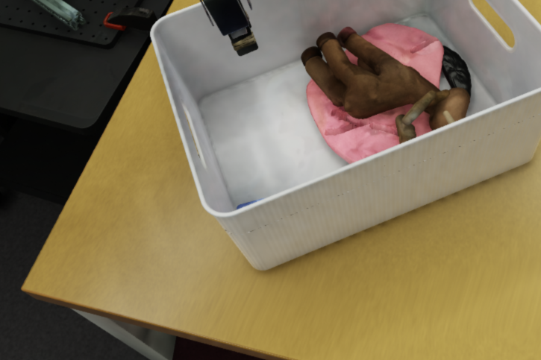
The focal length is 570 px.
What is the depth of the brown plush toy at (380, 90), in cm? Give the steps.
True size ≈ 8.1 cm
Edges: (365, 118), (397, 60)
Size in pixels = √((397 - 365)² + (118 - 60)²) = 66 px
Depth = focal length · true size / size in pixels = 570 · 8.1 / 66 = 70.0 cm
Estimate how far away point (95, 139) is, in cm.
182.9
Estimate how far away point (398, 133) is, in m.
0.70
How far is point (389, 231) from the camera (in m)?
0.66
